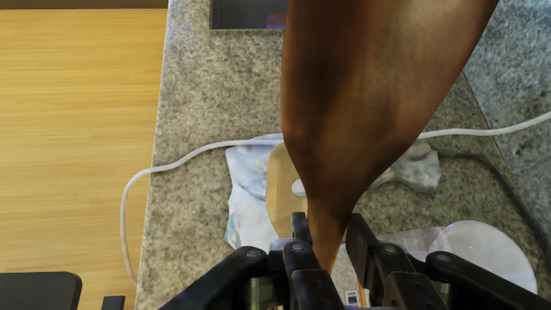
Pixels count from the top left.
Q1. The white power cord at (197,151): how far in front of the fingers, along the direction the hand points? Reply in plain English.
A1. For the fingertips to be even with the white power cord at (197,151), the arm must advance 33.0 centimetres.

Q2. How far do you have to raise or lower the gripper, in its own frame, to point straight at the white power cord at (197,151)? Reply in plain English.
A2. The TCP, moving up or down in gripper coordinates to center on the white power cord at (197,151), needs to go 2.5 centimetres down.

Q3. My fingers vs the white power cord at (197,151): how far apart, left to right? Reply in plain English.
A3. With respect to the gripper tips, the lateral displacement of the white power cord at (197,151) is 15.6 centimetres left.

